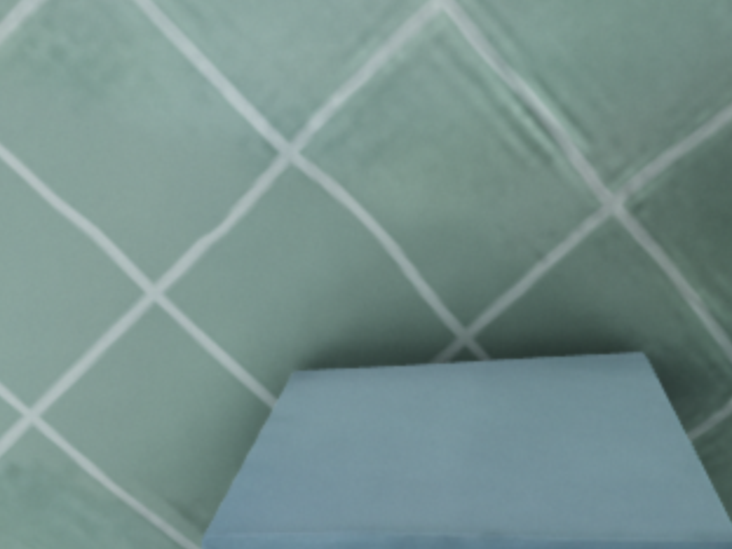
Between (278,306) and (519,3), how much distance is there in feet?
0.231

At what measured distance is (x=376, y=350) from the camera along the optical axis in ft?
0.564

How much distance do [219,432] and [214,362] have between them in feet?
0.051

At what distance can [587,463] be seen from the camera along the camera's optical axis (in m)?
0.123

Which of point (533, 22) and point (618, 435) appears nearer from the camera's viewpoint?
point (618, 435)

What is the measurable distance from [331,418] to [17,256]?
0.071m

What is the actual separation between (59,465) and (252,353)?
0.049 meters

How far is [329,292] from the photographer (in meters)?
0.170

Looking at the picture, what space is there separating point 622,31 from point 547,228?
0.036 m

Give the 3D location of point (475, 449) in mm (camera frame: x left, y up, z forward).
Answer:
(-17, -27, 130)

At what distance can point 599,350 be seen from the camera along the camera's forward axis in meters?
0.166

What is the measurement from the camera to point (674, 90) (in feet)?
0.506

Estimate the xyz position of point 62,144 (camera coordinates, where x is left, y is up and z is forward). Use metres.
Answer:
(0.054, 0.022, 0.169)

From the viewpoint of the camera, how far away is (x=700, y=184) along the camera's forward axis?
0.157 m

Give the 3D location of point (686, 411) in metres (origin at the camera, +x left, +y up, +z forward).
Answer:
(-0.066, -0.028, 0.168)

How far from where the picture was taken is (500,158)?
16.1 cm

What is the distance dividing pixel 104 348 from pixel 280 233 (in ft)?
0.142

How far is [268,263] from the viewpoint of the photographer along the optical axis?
17.0 cm

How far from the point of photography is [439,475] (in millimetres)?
122
